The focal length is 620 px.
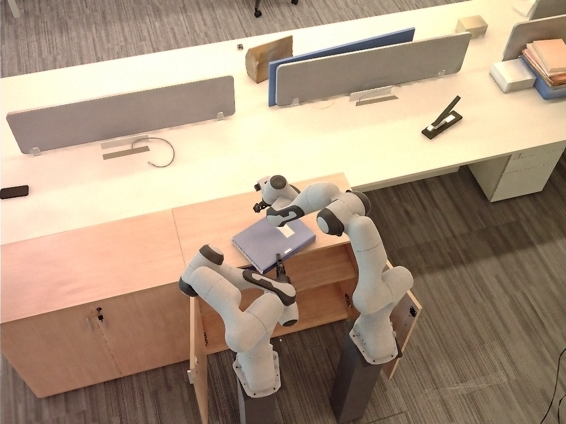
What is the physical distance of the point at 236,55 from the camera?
3984 mm

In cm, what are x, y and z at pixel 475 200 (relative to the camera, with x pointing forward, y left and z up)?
(426.9, -131.8, 8.2)

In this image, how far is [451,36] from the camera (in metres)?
3.655

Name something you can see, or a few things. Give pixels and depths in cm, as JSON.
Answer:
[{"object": "white box", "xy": [511, 78], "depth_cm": 380.0}, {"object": "cabinet door", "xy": [198, 344], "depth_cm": 289.3}, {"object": "blue folder", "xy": [257, 245], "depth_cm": 288.0}]

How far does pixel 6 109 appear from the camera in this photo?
364.0cm

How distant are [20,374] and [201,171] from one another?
1364mm

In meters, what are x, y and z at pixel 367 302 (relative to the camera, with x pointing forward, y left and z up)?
(2.265, -0.309, -0.329)

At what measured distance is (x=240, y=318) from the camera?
2194 millimetres

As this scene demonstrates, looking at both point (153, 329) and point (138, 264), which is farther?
point (153, 329)

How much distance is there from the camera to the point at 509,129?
364.9 centimetres

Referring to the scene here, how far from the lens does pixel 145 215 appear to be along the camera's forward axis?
301.6 cm

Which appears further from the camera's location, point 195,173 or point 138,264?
point 195,173

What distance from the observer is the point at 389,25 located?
4.216 metres

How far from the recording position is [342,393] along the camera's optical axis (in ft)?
10.061

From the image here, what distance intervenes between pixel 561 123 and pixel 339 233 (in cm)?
210.7

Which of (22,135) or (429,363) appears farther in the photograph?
(429,363)

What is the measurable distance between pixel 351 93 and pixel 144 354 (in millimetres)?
1899

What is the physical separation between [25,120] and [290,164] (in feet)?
4.626
